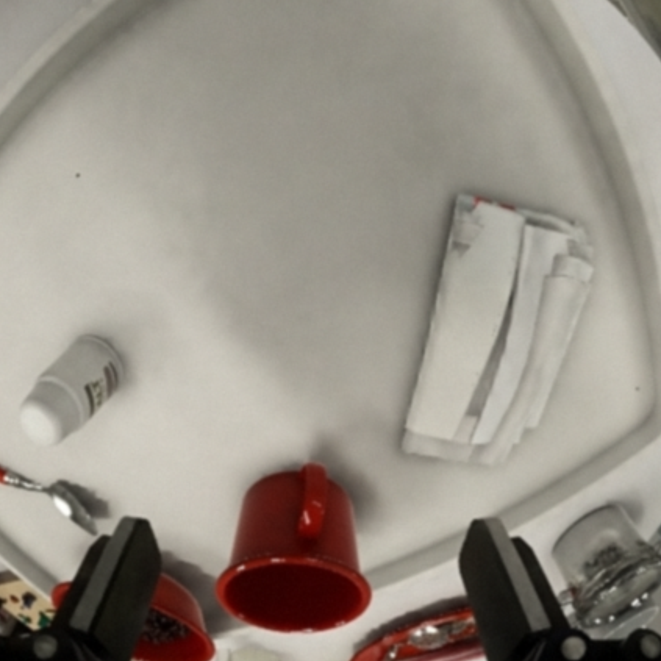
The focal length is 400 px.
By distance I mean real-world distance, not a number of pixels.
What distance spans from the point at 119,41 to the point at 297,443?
0.266m

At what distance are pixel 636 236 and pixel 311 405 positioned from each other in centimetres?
23.2

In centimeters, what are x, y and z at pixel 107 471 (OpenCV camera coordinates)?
(-16.7, 10.5, 25.5)

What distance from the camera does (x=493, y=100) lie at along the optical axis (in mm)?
179

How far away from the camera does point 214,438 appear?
0.245 m

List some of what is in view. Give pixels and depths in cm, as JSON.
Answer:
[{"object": "canister", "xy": [605, 536], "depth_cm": 26.8}, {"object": "red mug", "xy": [307, 527], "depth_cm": 19.4}, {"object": "white bottle", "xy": [80, 371], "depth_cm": 18.7}, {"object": "red bowl", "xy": [178, 658], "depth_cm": 29.0}, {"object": "white folded towel", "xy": [527, 296], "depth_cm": 20.5}, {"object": "spoon", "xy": [77, 511], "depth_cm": 26.3}]

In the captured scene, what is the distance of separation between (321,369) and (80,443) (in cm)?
18.8

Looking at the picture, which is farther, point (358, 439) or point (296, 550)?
point (358, 439)

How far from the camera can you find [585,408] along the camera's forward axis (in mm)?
251

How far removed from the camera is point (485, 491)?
0.896ft

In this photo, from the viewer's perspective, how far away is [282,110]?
0.590 ft

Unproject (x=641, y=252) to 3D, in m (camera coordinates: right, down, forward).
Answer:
(0.197, -0.051, 0.198)

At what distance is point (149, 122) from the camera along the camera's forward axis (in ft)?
0.581

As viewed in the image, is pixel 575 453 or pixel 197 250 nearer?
pixel 197 250

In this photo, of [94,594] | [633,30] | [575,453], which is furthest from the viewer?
[575,453]

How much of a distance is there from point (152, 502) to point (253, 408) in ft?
0.413

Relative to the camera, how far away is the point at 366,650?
1.100 ft

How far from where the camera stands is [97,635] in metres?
0.053
